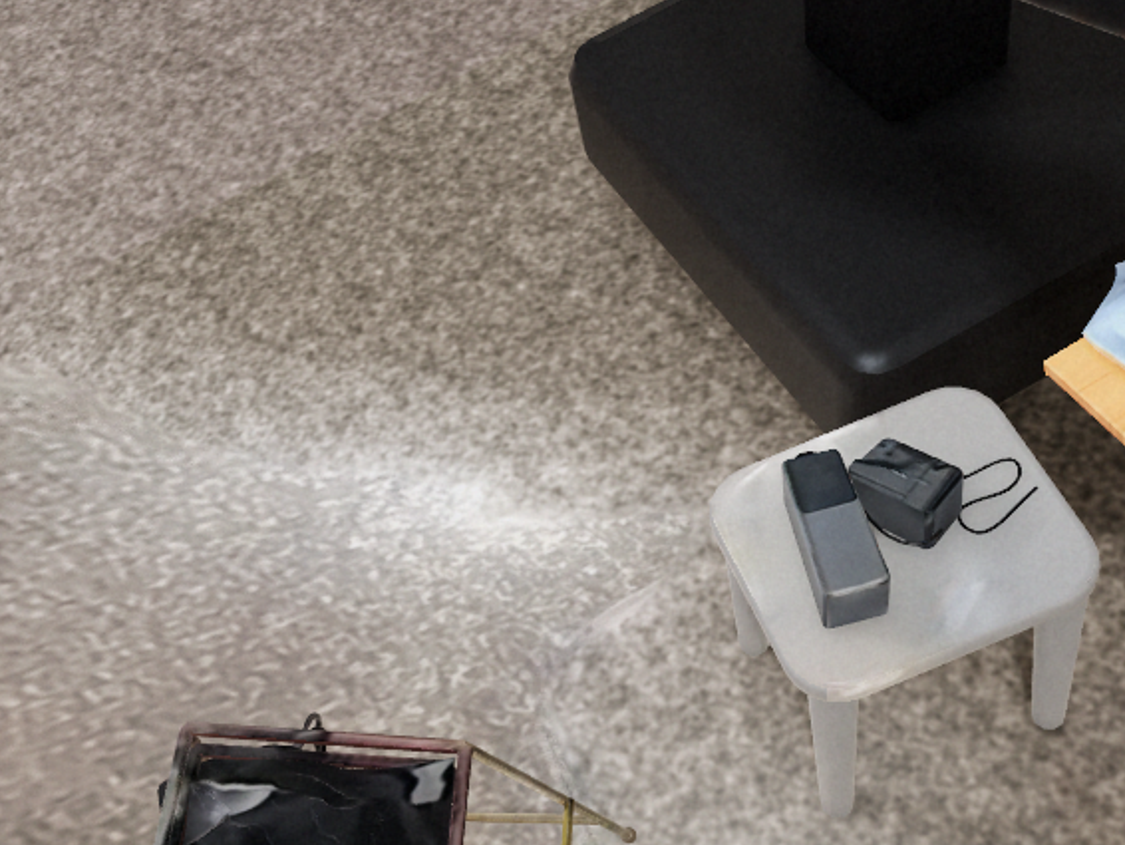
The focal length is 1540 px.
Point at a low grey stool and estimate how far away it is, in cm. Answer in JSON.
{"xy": [986, 585], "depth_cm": 123.2}
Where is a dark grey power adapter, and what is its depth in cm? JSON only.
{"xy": [825, 484], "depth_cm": 123.8}
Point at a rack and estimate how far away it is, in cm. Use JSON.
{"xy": [197, 754], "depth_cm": 121.7}
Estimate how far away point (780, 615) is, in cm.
125.5
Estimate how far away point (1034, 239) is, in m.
1.45
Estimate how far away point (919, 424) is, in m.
1.33
